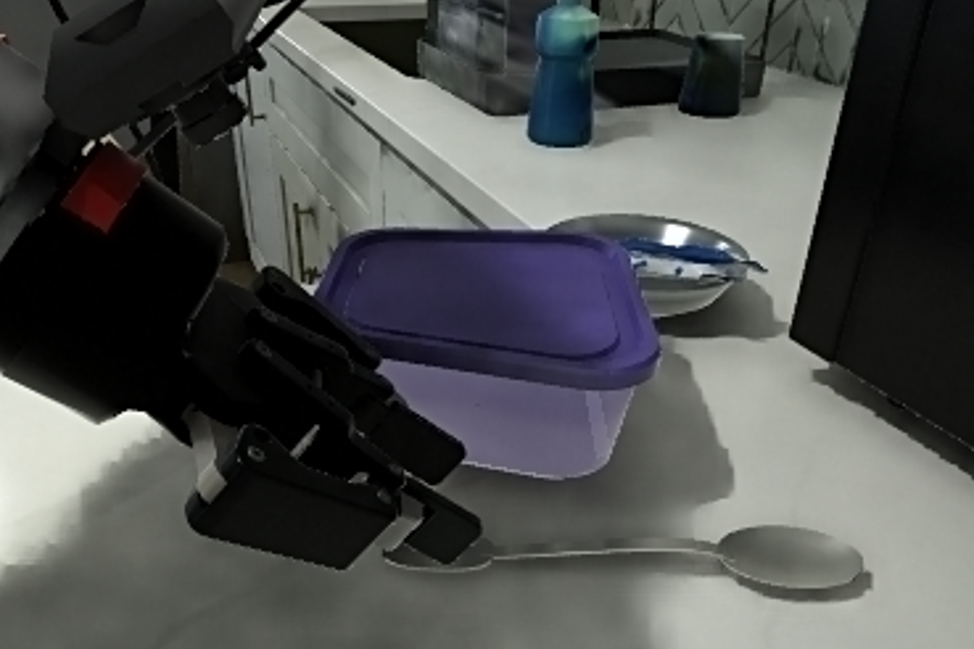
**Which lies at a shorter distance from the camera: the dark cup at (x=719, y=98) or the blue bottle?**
The blue bottle

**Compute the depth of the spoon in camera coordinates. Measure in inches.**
14 inches

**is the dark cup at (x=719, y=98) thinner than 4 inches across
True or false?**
True

